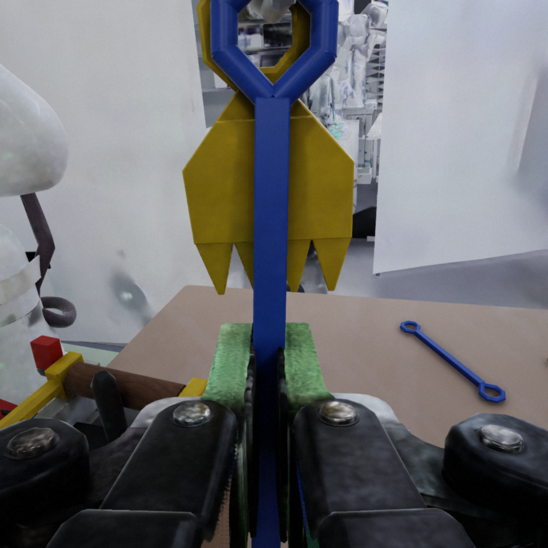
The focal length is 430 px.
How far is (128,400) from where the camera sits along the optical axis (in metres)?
0.225

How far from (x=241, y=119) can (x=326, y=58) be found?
2.2 cm

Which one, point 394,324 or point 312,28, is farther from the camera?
point 394,324

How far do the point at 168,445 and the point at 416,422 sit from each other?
375 mm

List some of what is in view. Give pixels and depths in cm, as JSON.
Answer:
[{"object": "red block", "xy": [45, 354], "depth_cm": 24.2}, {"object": "link", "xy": [465, 369], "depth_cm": 43.0}]

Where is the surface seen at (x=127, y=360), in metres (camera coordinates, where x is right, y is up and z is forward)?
(-0.166, -0.099, 0.483)

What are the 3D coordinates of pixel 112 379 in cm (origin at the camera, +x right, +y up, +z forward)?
(-8.1, -5.3, 21.5)

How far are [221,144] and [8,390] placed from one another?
276mm

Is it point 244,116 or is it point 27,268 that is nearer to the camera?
point 244,116

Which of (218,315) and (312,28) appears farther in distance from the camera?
(218,315)

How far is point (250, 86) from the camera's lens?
0.077 meters

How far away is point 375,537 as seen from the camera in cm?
3.3

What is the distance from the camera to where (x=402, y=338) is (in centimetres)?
49.5

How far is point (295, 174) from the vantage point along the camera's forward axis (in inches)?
3.70

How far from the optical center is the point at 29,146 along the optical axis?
1.358ft

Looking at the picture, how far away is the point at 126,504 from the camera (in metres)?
0.041

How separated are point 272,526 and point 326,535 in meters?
0.067

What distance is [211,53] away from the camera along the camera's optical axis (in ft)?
0.252
